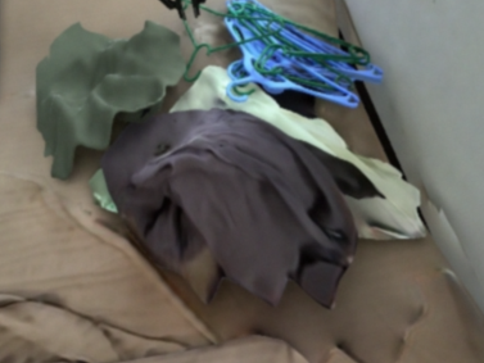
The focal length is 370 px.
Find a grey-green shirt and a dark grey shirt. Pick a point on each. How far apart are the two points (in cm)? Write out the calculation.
Grey-green shirt: at (99, 78), depth ≈ 90.1 cm
Dark grey shirt: at (206, 180), depth ≈ 65.2 cm
Difference across the image ≈ 38.1 cm
Depth difference = 90.1 − 65.2 = 24.9 cm
Distance = √(difference across the image² + depth difference²) = √(38.1² + 24.9²) = 45.5 cm
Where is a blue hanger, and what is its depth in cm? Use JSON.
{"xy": [340, 100], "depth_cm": 80.9}
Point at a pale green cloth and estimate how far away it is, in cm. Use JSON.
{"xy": [98, 186], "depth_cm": 75.8}
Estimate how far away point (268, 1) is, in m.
1.04
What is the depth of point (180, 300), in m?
0.66
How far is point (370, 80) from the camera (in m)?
0.88
